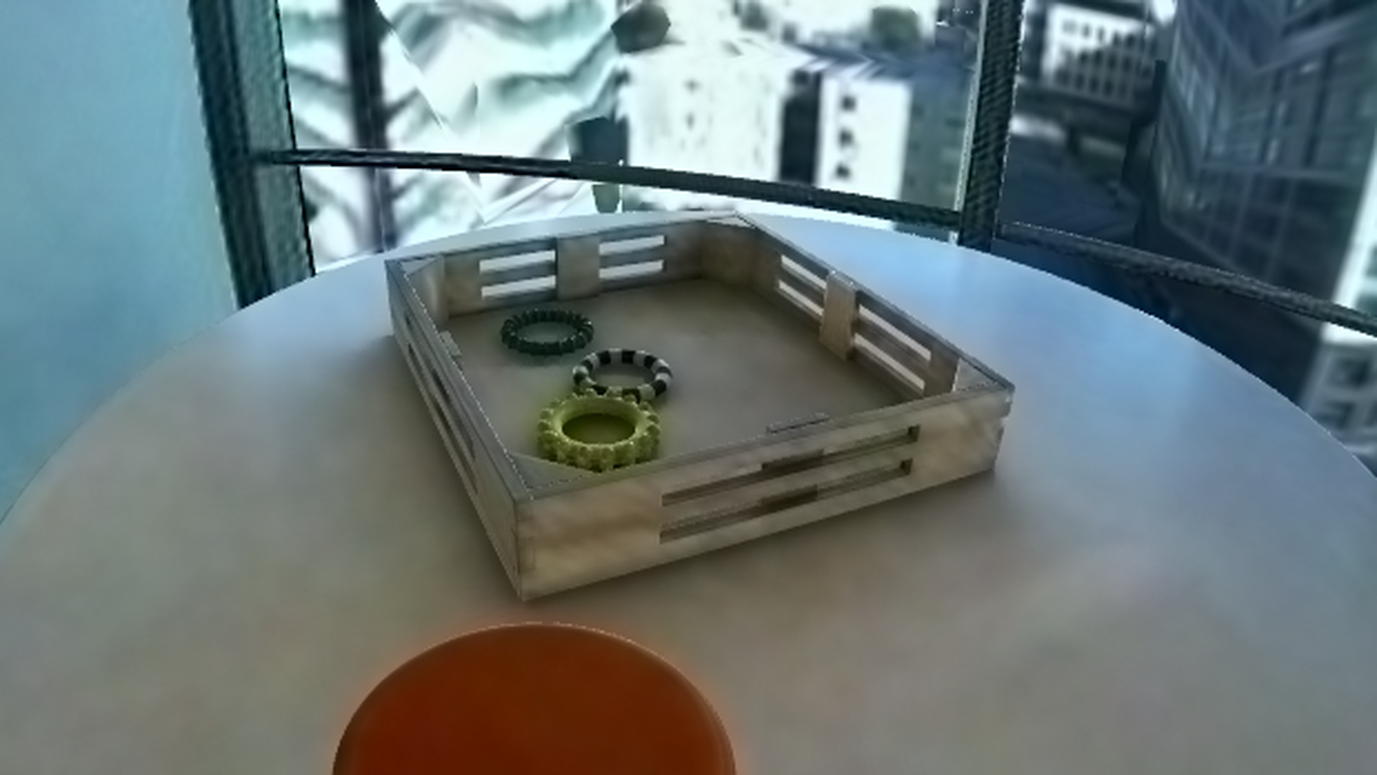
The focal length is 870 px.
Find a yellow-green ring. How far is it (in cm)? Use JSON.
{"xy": [576, 454], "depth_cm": 45.0}
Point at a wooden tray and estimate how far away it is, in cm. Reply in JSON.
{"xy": [751, 360], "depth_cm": 55.3}
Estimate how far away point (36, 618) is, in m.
0.362
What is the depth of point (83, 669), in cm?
33.7
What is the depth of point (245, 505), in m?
0.437
